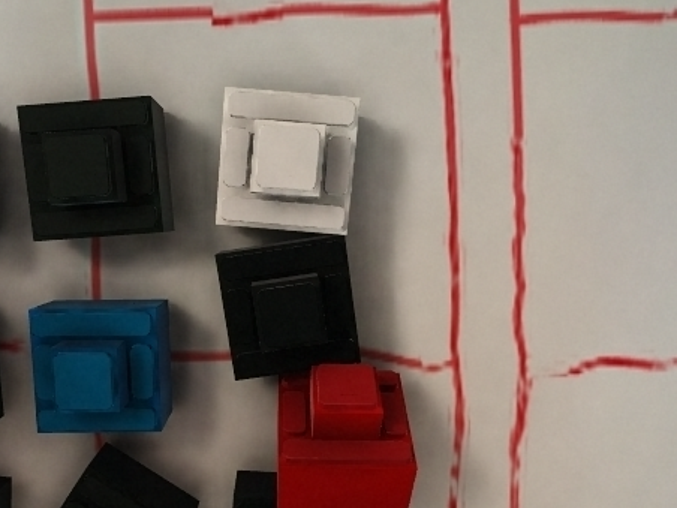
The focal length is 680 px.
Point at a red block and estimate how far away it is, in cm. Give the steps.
Location: (372, 465)
Edges: (277, 441), (411, 441)
Size in the image = 411 - 277 = 134 px
Real size ≈ 3.2 cm
Depth = focal length · real size / size in the image = 680 · 3.2 / 134 = 16.2 cm
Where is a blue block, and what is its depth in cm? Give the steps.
Location: (123, 372)
Edges: (33, 367), (170, 363)
Size in the image = √((170 - 33)² + (367 - 363)²) = 137 px
Real size ≈ 3.5 cm
Depth = focal length · real size / size in the image = 680 · 3.5 / 137 = 17.4 cm
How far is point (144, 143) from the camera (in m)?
0.160
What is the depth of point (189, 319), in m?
0.189
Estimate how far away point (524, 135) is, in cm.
17.9
